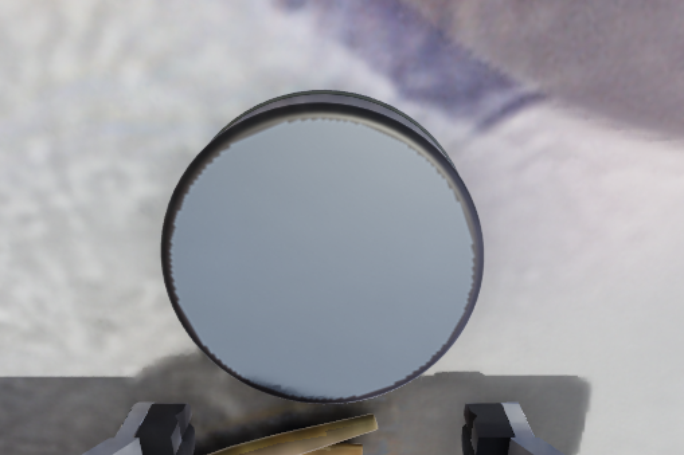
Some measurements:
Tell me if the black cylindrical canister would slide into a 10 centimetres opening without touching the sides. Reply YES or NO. YES
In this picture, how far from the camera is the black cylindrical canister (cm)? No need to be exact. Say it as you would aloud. thirteen centimetres
